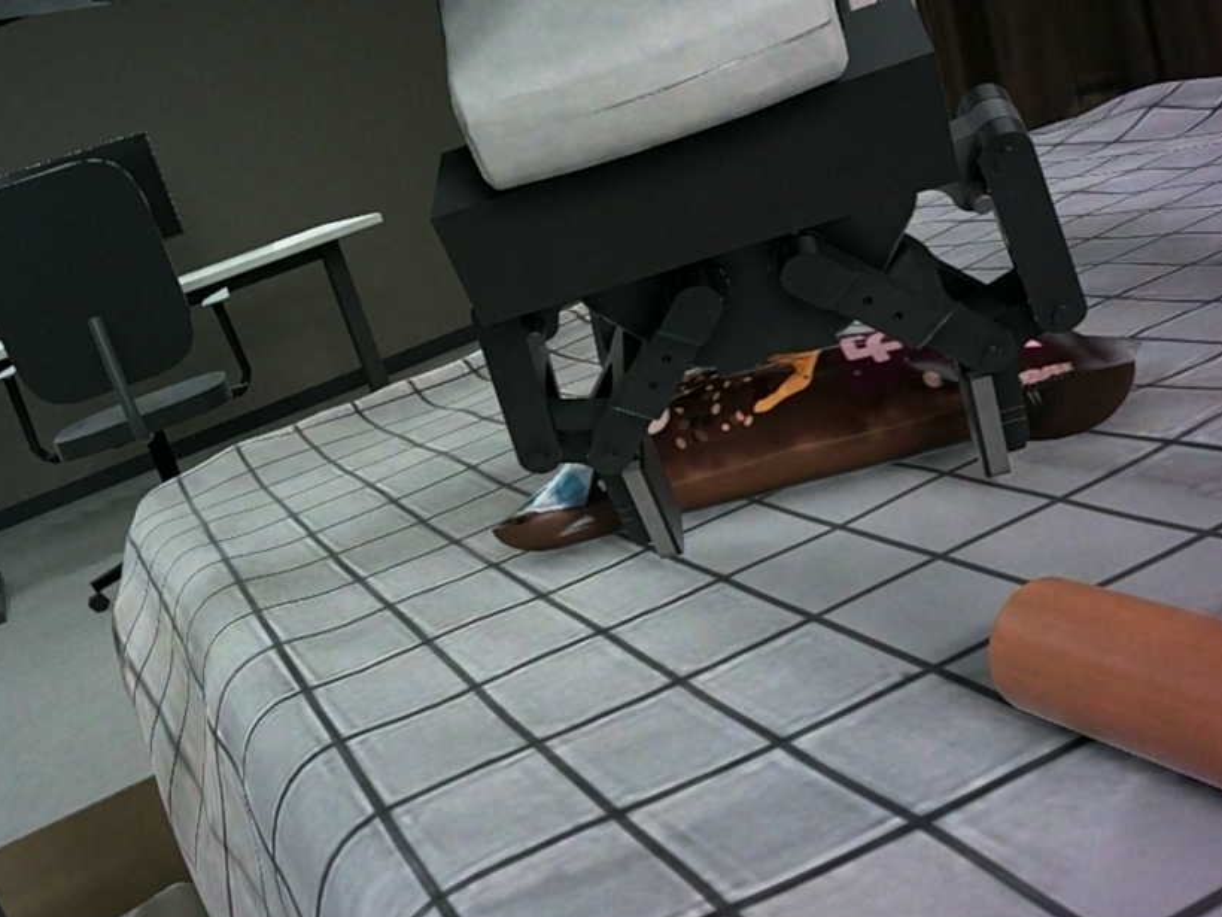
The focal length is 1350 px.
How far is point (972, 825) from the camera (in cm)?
22.9
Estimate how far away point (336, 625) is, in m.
0.444
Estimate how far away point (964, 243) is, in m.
0.717
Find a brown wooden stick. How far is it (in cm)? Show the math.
Position in the image: (1051, 658)
Edges: (1123, 749), (1179, 607)
Apparent size = √((1179 - 1123)² + (749 - 607)²) = 153 px
Actual size ≈ 2.5 cm
Depth = focal length × actual size / apparent size = 1350 × 2.5 / 153 = 22.1 cm
